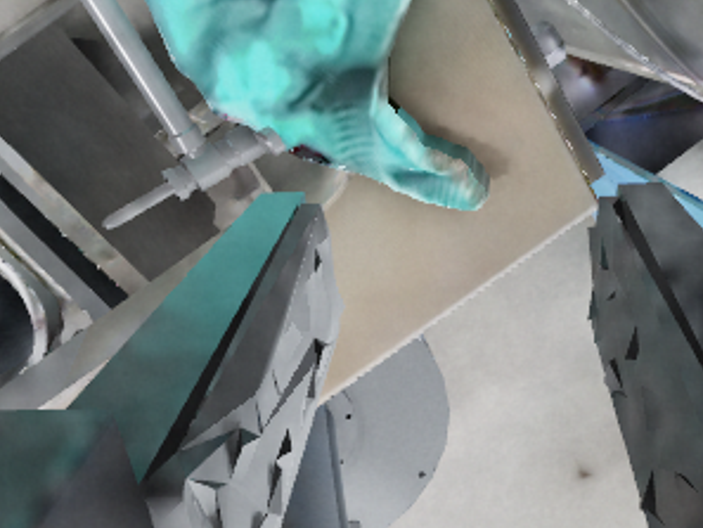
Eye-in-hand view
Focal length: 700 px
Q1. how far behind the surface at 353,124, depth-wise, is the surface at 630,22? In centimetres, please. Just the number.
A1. 32.0

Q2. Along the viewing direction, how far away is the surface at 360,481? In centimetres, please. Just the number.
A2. 116.8

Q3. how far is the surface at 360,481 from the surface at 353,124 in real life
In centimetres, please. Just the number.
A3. 99.2

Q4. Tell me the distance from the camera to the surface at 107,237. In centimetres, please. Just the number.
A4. 38.3

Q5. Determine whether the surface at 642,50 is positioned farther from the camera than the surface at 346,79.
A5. Yes

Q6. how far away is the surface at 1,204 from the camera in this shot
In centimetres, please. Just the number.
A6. 35.1

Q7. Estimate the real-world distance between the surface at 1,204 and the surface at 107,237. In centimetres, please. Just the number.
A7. 4.9

